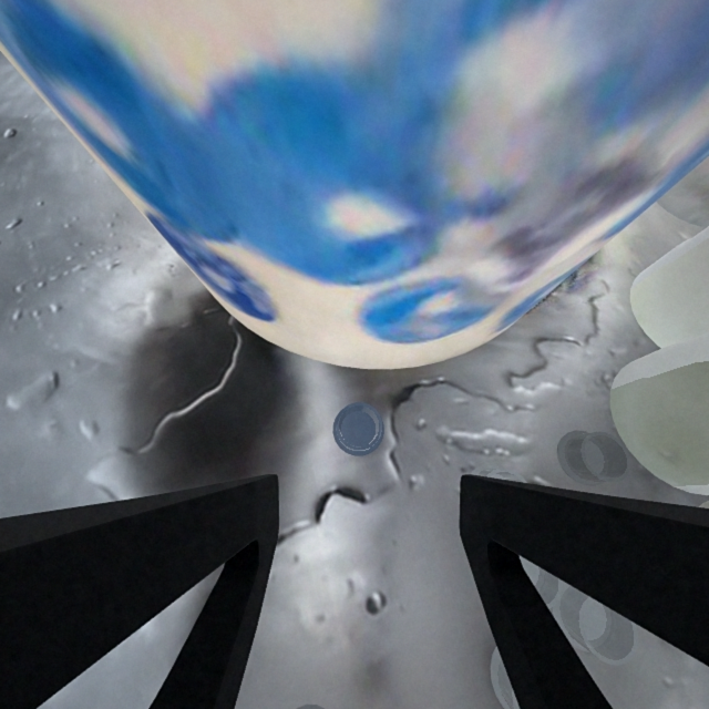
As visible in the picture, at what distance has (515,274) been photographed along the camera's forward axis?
0.075m

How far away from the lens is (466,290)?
0.078m

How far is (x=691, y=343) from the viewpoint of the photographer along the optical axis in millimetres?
116

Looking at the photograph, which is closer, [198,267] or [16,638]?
[16,638]

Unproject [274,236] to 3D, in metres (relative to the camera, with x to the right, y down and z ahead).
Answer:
(-0.017, -0.024, 0.063)

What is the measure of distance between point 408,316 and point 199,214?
5.7 centimetres

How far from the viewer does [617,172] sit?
0.164 feet

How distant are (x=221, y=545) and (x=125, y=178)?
3.14 inches

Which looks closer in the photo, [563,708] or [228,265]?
[563,708]

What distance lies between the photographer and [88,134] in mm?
61

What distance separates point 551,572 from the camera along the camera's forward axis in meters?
0.039

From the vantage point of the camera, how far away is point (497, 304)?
92mm

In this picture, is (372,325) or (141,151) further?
(372,325)

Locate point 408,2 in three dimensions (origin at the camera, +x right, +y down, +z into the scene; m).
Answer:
(0.005, -0.033, 0.028)

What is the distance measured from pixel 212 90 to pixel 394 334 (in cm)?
7.5

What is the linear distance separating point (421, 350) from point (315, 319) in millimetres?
46

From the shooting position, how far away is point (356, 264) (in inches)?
2.62

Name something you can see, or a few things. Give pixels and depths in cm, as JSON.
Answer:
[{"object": "small grey cap", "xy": [588, 451], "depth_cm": 13.2}, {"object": "small blue cap", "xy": [356, 423], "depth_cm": 13.5}]
